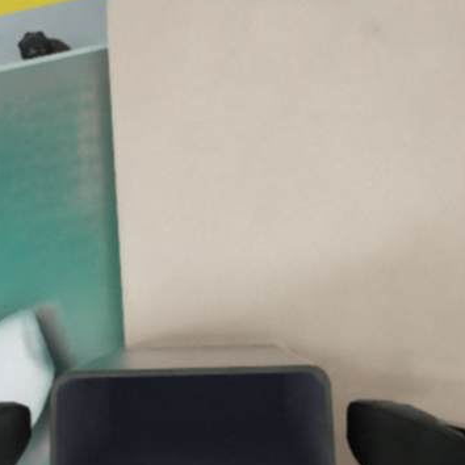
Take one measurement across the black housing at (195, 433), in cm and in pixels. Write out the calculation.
Actual size ≈ 5.5 cm
Edges: (50, 437), (333, 430)
Size in the image = √((333 - 50)² + (437 - 430)²) = 283 px
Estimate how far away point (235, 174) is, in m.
0.141
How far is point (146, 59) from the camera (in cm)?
14.5
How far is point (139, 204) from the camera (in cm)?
14.0
